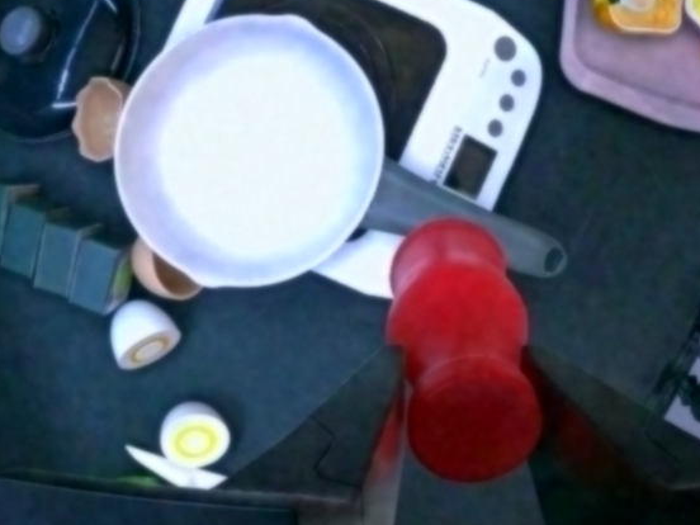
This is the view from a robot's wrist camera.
### Of the two, the black round toy pot lid seen at <15, 81> and the red container seen at <434, 313>, which one is farther back?
Options: the red container | the black round toy pot lid
the black round toy pot lid

### Looking at this photo, what's the depth of the spot at <468, 184>?
Options: 57.0 cm | 28.2 cm | 115.5 cm
28.2 cm

### which one is more distant the spot at <322, 303> or the spot at <266, 34>
Options: the spot at <266, 34> | the spot at <322, 303>
the spot at <322, 303>

### Estimate the distance between the camera and the toy frying pan seen at <217, 188>.
Options: 11.9 cm | 7.9 cm | 26.8 cm | 17.9 cm
26.8 cm

### Depth check: which is nearer the camera, the spot at <8, 337> or the dark rectangular block seen at <48, 275>?
Options: the dark rectangular block seen at <48, 275> | the spot at <8, 337>
the dark rectangular block seen at <48, 275>

### Taking depth into account, what's the distance between the spot at <620, 114> and the red container seen at <434, 313>?
Options: 215.8 cm | 26.4 cm | 107.1 cm | 53.1 cm
26.4 cm

### Taking 40 cm as the threshold, is the spot at <57, 81> beyond it from the camera?
Options: No | Yes
No

